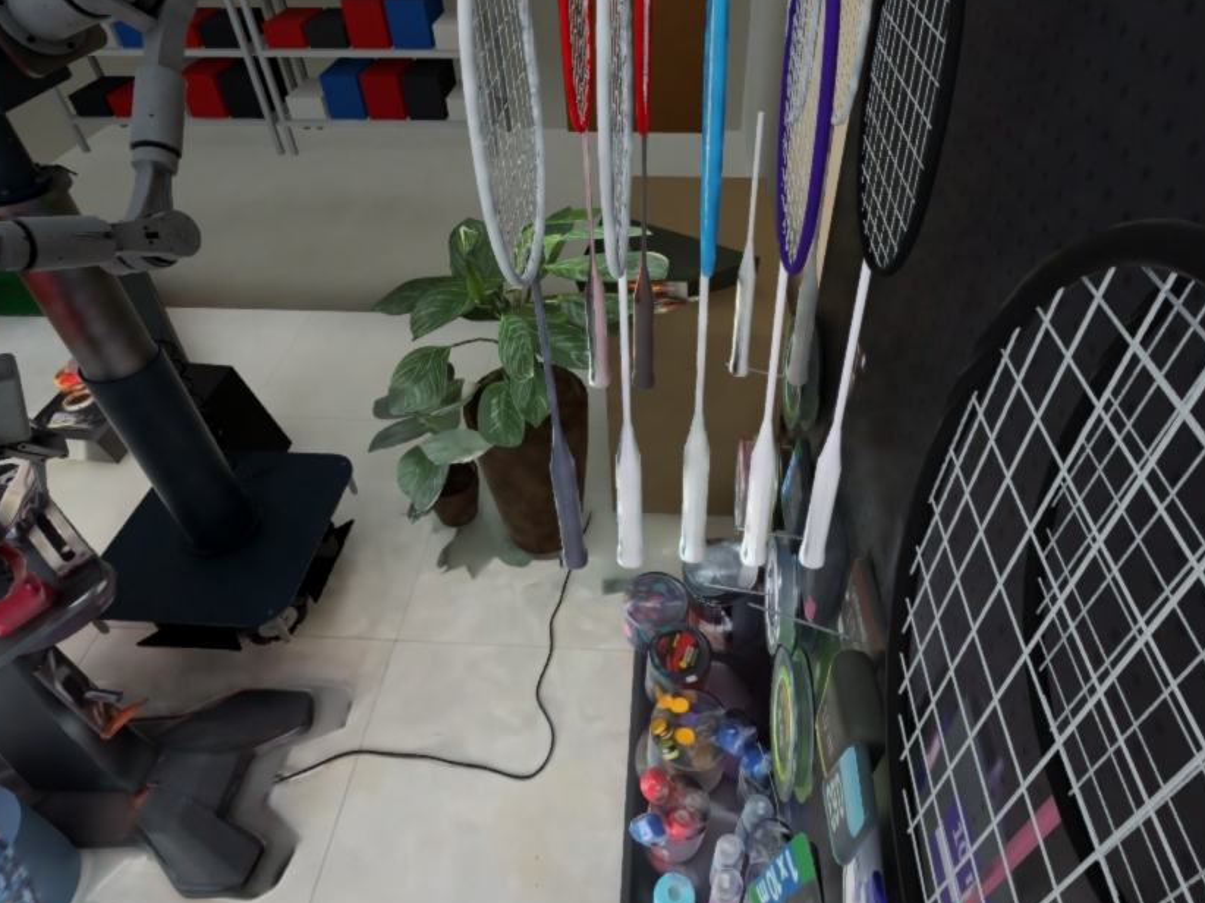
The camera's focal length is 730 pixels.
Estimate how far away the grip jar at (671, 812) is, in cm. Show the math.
True span ~ 16.5 cm
Endpoints: (659, 857), (682, 774)
Span in pixels = sqrt((682 - 659)**2 + (857 - 774)**2) = 86 px
Depth = focal length * true span / span in pixels = 730 * 16.5 / 86 = 140.1 cm
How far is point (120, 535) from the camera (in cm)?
186.1
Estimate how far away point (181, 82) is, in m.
1.002
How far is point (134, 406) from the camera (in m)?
1.507
